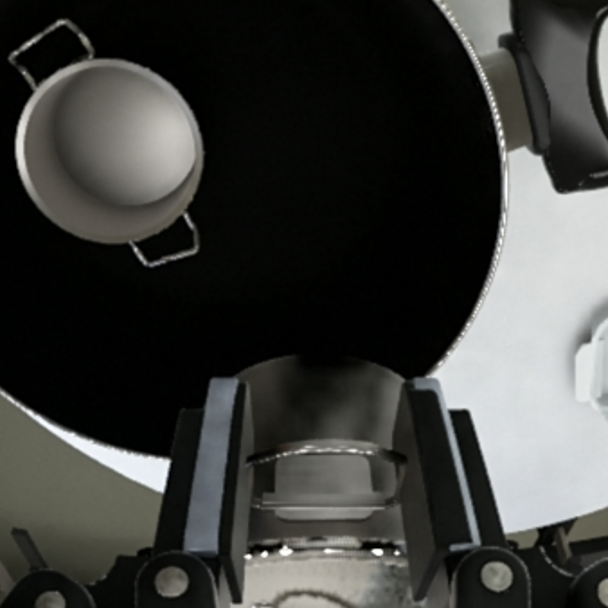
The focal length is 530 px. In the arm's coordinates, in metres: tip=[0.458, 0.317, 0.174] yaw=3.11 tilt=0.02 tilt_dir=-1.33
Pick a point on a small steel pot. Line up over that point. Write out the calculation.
Small steel pot: at (94, 148)
Where the gripper would land: (312, 154)
Offset right in the image ≈ -0.112 m
Offset up in the image ≈ 0.010 m
Image right, in the arm's axes = (cos(yaw), sin(yaw)) = (cos(3.11), sin(3.11)) = (-1.000, 0.032)
Image up, in the arm's axes = (-sin(yaw), cos(yaw)) = (-0.032, -1.000)
Move = offset right × image right + offset up × image up = -0.112 × (-1.000, 0.032) + 0.010 × (-0.032, -1.000) = (0.112, -0.014) m
Goal = tip + move = (0.458, 0.317) + (0.112, -0.014) = (0.570, 0.303) m
Length of the move = √(0.112² + (-0.014)²) = 0.113 m
Lined up to begin with (within 0.02 m)? 0.113 ≥ 0.02, so no
